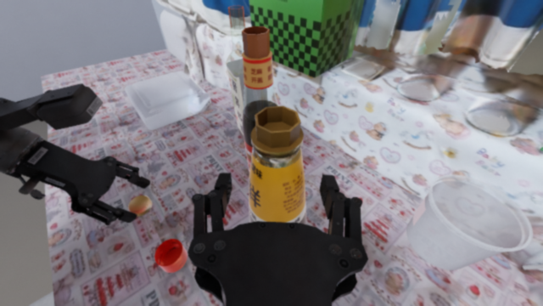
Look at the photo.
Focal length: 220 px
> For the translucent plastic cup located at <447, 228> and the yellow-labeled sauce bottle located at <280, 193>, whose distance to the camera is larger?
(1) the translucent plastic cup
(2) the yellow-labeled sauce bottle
(1) the translucent plastic cup
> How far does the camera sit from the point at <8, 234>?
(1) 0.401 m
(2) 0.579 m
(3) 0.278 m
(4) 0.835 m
(4) 0.835 m
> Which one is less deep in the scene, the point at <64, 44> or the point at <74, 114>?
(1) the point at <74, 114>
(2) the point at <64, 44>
(1) the point at <74, 114>
